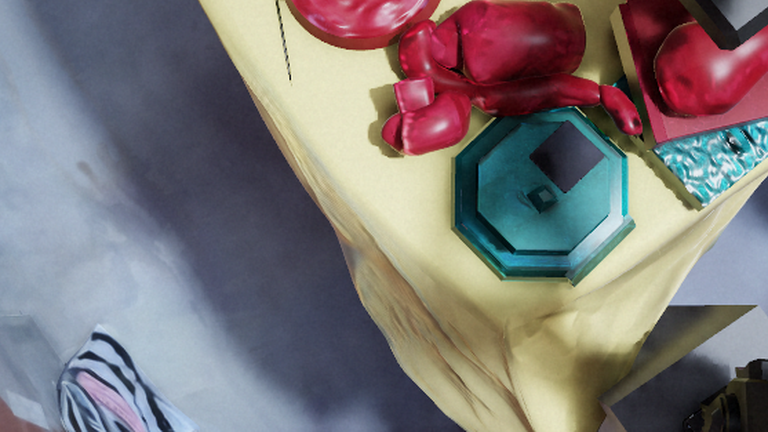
For the dark grey rectangular slab @ column 566, row 148, the width is 4.2 centimeters.
The range from the camera to the dark grey rectangular slab @ column 566, row 148 is 73.0 centimeters.
